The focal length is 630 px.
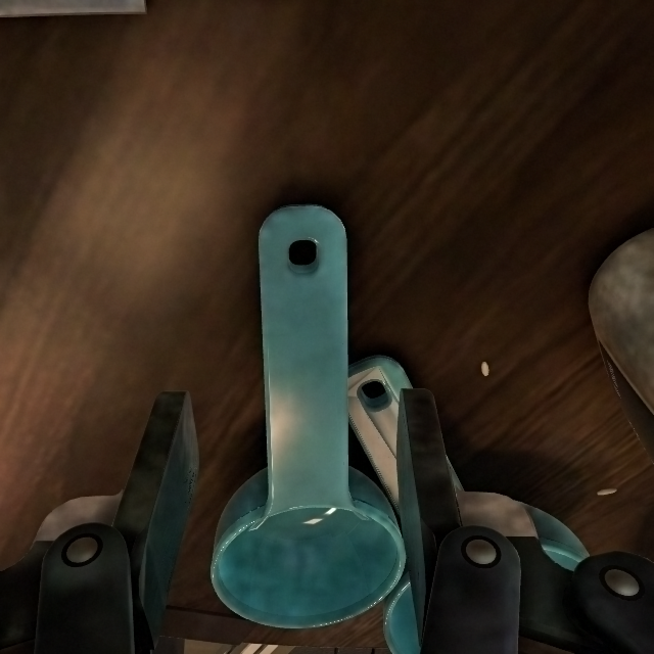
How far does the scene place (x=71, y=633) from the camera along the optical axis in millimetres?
81

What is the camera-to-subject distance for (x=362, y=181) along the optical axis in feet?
0.496

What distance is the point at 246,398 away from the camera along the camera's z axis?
0.195 metres

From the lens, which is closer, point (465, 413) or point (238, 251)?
point (238, 251)

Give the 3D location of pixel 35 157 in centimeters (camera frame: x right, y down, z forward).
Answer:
(-6.4, -3.7, 13.9)

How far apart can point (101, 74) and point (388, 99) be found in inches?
2.38

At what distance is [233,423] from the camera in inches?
7.97

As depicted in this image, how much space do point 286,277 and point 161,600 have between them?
0.251 ft

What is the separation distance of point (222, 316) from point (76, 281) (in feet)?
0.126

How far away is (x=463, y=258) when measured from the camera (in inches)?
6.65

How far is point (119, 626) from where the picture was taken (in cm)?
8.2

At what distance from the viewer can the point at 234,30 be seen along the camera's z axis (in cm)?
12.6

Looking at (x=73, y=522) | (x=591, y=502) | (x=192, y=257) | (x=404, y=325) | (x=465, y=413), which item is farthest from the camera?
(x=591, y=502)

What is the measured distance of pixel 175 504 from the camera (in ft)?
0.383

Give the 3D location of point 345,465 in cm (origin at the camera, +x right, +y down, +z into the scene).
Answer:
(0.5, 3.9, 17.7)

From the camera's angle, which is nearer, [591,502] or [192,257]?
[192,257]

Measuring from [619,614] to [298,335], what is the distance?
0.097 meters
